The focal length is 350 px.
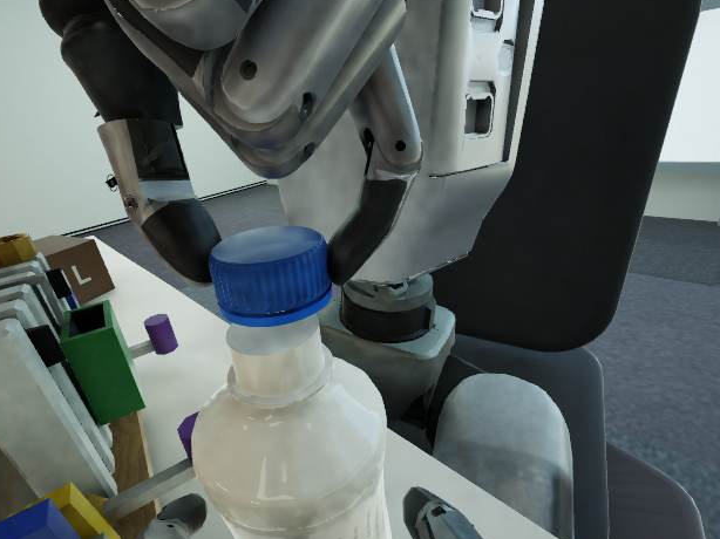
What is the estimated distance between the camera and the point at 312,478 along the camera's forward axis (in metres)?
0.09

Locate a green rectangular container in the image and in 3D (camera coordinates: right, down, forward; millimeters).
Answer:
(113,391), at (-137, 68, 179)

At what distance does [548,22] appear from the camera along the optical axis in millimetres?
469

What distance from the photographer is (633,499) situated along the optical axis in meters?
0.42

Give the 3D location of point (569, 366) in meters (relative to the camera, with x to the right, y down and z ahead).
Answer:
(0.327, 0.157, 0.588)

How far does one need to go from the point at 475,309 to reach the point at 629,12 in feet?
1.31

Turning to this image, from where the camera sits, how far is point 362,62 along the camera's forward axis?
70mm

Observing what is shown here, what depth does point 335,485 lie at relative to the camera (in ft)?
0.29

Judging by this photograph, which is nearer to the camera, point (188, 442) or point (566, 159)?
point (188, 442)

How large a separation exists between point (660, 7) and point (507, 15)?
1.102 ft

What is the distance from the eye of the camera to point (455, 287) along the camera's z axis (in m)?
0.61

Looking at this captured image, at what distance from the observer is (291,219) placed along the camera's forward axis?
321 mm

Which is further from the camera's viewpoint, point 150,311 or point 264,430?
point 150,311

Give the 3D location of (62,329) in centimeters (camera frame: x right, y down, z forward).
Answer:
(-15.7, 3.2, 17.0)

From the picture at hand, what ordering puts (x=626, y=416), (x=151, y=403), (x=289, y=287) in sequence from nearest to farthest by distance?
1. (x=289, y=287)
2. (x=151, y=403)
3. (x=626, y=416)

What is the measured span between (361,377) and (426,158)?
142mm

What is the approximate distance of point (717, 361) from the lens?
1.37m

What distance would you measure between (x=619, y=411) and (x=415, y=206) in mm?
1321
